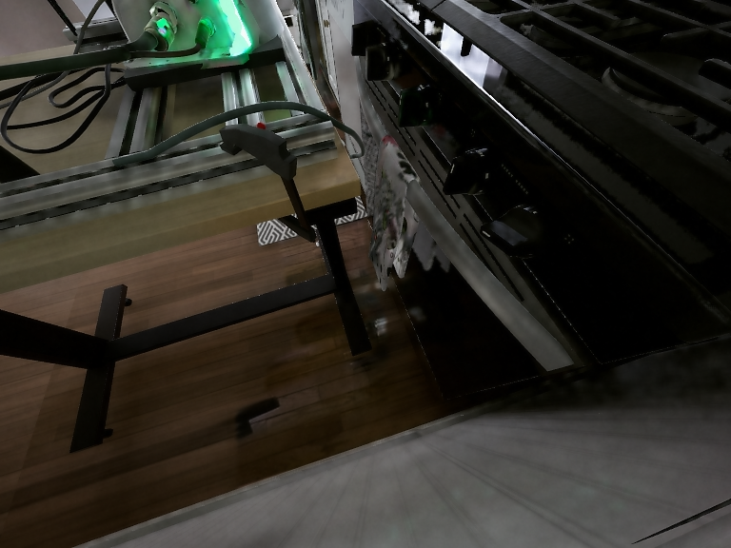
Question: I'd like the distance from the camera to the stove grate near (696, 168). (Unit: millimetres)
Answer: About 140 millimetres

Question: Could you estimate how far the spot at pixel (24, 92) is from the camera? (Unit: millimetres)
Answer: About 409 millimetres

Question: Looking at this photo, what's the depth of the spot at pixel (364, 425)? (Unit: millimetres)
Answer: About 898 millimetres

